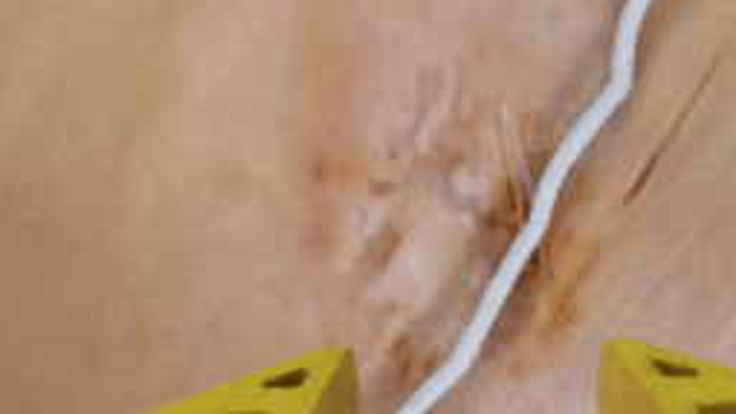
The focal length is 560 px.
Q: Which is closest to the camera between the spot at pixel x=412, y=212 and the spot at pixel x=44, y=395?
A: The spot at pixel x=412, y=212.
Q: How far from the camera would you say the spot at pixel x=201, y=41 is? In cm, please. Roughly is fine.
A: ~20 centimeters.
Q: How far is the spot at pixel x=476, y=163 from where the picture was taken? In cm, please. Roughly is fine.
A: ~19 centimeters.
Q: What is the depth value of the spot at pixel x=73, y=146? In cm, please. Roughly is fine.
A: ~21 centimeters.
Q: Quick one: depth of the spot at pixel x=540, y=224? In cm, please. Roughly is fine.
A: ~17 centimeters.
